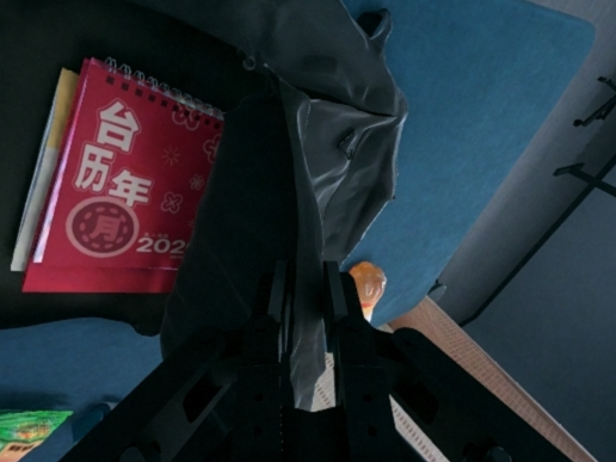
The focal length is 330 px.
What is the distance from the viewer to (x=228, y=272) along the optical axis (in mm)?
200

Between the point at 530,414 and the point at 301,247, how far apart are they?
1.442m

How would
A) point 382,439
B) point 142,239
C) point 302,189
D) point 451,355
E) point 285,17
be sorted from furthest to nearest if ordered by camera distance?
point 451,355, point 142,239, point 285,17, point 302,189, point 382,439

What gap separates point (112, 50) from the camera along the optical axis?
207 mm

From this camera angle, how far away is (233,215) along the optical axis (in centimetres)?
19.1

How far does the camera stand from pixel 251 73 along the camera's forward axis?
0.267 metres

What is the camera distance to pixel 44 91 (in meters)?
0.202

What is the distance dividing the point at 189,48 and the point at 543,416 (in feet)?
5.161

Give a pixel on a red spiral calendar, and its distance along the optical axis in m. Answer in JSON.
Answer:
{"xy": [102, 188], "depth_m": 0.224}

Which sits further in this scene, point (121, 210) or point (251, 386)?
point (121, 210)

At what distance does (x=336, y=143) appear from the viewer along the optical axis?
34.0 centimetres

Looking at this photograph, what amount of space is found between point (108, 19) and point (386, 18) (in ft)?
0.676

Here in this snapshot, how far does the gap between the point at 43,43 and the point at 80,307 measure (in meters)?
0.220

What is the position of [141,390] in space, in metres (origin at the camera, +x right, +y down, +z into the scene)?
(-0.049, 0.047, 0.093)

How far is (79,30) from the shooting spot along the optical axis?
19.2 centimetres

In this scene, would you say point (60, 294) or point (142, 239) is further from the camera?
point (60, 294)

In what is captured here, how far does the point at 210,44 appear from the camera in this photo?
0.235 meters

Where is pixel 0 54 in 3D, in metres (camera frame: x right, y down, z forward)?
(-0.169, -0.097, 0.180)
